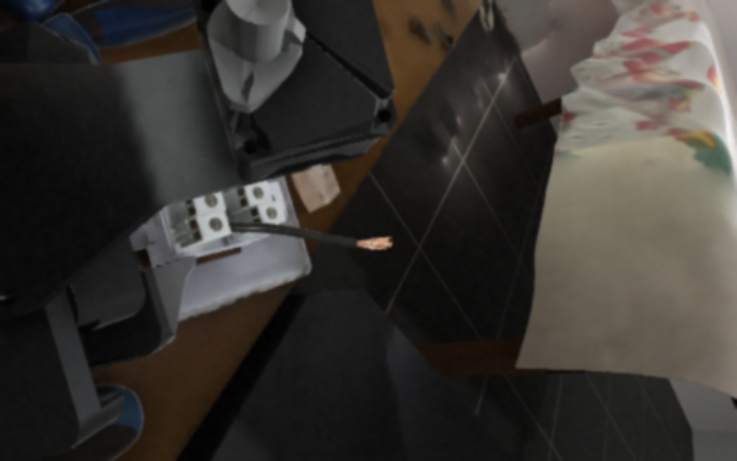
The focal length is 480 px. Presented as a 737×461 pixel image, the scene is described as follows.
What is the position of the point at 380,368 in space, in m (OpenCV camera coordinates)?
(0.015, 0.170, 0.590)

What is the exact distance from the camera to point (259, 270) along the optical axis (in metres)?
0.237

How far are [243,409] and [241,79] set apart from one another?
0.435 metres

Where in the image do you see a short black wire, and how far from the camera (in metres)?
[330, 238], 0.214 metres

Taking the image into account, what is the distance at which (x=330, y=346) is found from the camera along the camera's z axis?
0.538 metres

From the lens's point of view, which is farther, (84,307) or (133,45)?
(133,45)

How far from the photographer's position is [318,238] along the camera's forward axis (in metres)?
0.209

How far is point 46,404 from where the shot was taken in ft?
0.296

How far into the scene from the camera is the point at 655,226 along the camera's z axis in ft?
1.777

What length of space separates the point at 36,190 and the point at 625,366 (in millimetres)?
508

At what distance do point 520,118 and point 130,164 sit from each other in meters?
1.810

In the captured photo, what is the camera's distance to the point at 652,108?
0.732 metres

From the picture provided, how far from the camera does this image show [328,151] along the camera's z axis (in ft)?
0.258

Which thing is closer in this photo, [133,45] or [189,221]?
[189,221]

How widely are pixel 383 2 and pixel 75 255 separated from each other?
35.9cm

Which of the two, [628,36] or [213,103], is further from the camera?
[628,36]

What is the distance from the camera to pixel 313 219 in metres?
0.274

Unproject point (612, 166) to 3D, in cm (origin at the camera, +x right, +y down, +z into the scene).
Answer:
(34.2, -9.0, 66.7)
